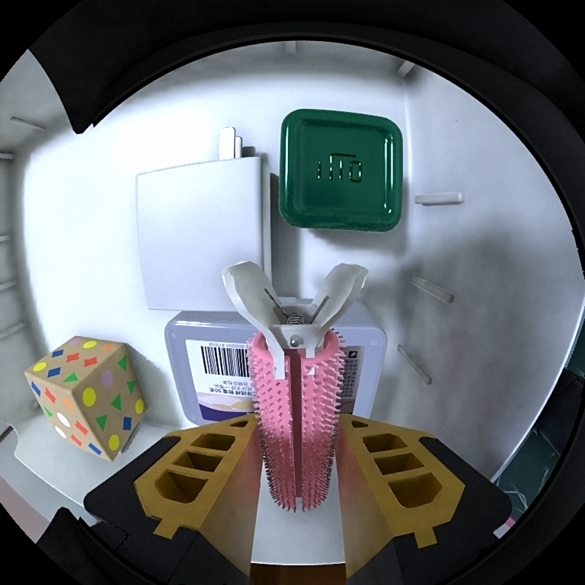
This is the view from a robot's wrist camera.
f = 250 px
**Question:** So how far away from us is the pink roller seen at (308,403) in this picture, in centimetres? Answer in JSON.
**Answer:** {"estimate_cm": 5.9}

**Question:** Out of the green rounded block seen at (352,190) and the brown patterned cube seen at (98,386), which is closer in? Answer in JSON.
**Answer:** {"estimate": "green rounded block"}

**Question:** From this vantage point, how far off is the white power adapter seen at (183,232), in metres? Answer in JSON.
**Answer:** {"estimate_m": 0.083}

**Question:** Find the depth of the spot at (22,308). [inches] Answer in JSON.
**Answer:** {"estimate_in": 5.0}

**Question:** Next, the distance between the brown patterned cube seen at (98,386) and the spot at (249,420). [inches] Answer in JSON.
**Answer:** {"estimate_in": 3.7}

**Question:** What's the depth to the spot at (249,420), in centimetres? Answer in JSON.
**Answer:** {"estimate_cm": 7.8}

